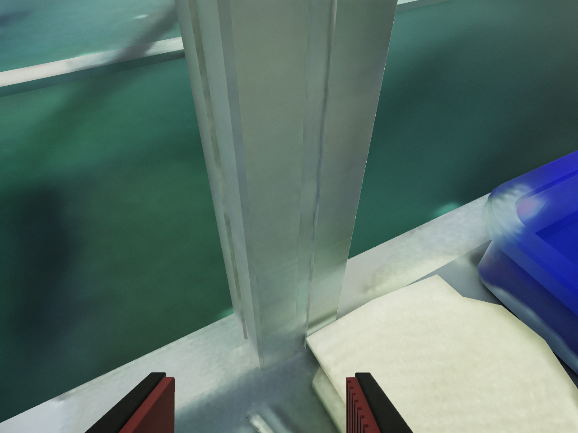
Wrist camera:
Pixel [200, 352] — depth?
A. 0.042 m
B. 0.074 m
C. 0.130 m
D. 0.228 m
D. 0.228 m
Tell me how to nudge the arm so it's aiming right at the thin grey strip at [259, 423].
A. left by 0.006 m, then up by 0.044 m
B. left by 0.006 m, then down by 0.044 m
B. left by 0.006 m, then down by 0.044 m
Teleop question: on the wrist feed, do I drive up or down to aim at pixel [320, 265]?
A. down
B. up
B. up
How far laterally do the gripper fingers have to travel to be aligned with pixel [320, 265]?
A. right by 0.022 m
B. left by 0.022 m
A. right by 0.022 m
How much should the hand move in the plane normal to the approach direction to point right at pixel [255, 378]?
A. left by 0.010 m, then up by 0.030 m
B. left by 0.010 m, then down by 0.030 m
B. left by 0.010 m, then down by 0.030 m
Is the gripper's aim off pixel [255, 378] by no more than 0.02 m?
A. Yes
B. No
B. No
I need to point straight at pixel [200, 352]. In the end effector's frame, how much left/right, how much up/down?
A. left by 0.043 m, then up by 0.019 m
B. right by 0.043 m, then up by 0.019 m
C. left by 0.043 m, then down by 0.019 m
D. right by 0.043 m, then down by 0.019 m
C. left by 0.043 m, then down by 0.019 m
